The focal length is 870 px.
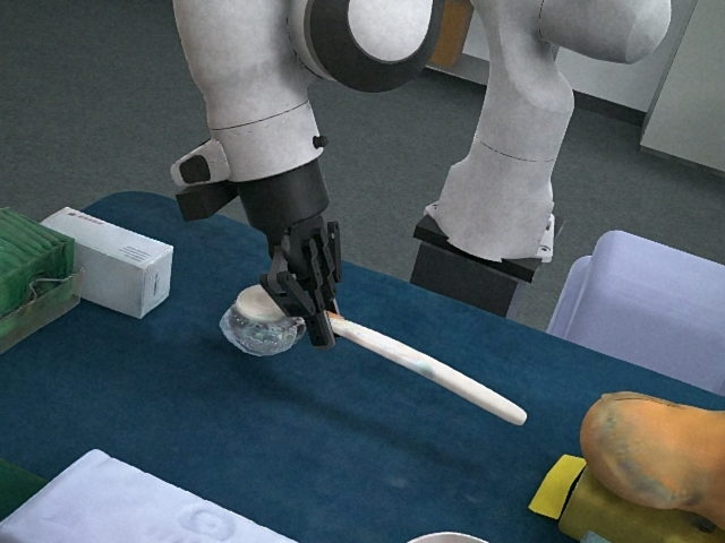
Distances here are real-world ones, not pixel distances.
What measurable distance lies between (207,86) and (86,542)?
36.0 centimetres

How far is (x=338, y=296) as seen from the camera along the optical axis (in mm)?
1005

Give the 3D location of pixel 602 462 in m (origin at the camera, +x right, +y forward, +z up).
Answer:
(0.194, 0.704, -0.155)

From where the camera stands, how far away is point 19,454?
2.282 ft

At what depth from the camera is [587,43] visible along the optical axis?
39.21 inches

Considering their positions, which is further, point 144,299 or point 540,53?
point 540,53

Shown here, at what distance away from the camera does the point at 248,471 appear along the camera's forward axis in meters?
0.734

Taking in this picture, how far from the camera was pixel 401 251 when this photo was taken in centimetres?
277.5

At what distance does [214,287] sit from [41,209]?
174.2 centimetres

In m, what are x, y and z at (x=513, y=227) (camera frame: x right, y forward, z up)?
(0.197, 1.133, 0.057)

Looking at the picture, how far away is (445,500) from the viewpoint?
2.476 ft

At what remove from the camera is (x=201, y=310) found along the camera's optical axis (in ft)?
3.025

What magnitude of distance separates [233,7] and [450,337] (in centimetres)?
46.3

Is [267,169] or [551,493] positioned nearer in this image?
[267,169]

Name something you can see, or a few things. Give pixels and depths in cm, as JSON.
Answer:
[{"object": "orange plush toy", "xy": [659, 453], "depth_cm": 68.5}, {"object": "green rectangular package", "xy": [54, 299], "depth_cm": 83.7}]

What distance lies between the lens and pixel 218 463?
73.4 centimetres

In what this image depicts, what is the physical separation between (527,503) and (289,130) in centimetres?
38.8

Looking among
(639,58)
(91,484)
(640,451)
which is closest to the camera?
(91,484)
